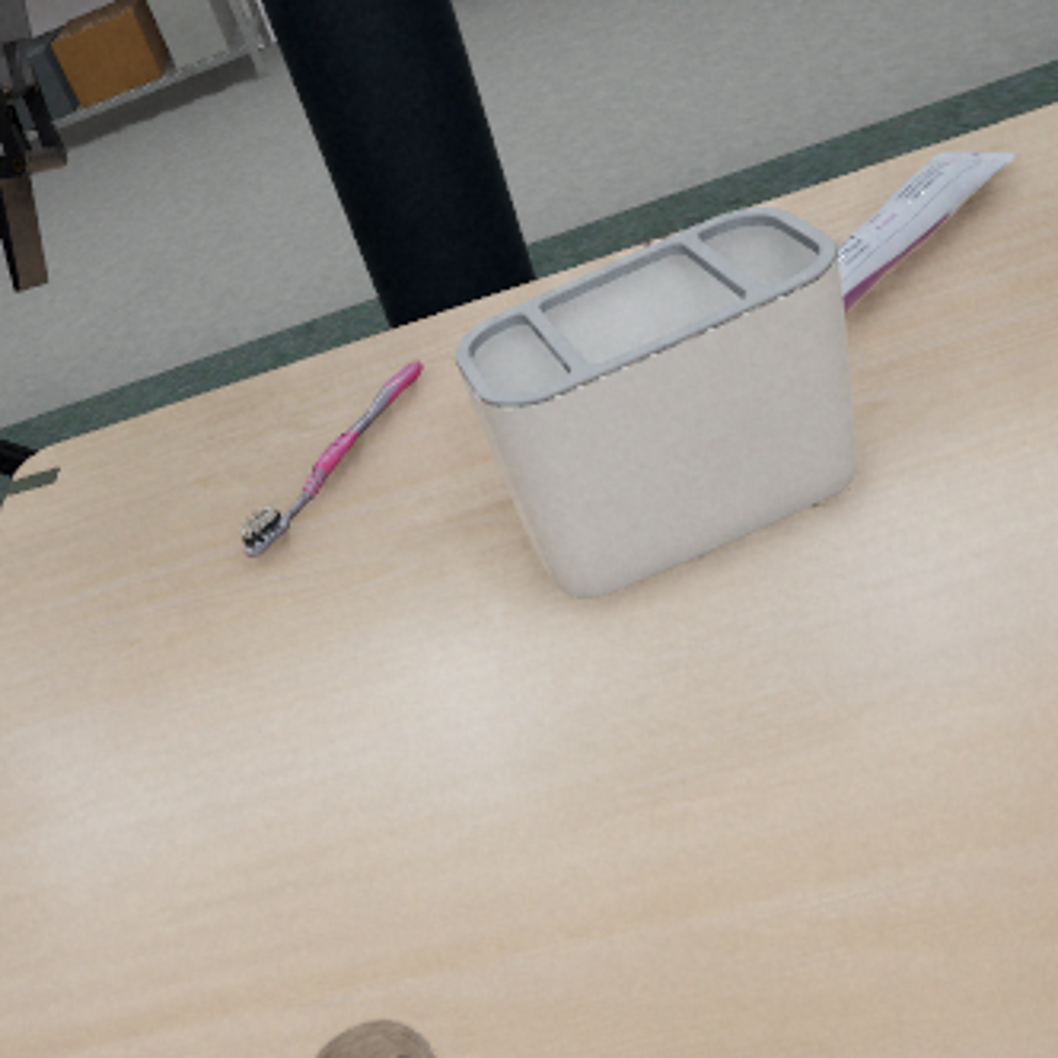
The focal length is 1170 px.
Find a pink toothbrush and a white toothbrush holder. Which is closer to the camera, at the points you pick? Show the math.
Pink toothbrush: pixel (269, 524), depth ≈ 63.3 cm
White toothbrush holder: pixel (689, 358), depth ≈ 45.3 cm
Comparison: 45.3 < 63.3
Answer: white toothbrush holder
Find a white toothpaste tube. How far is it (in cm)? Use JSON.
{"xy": [919, 199], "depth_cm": 63.1}
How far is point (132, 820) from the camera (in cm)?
51.2
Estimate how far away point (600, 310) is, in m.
0.522
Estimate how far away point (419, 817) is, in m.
0.457
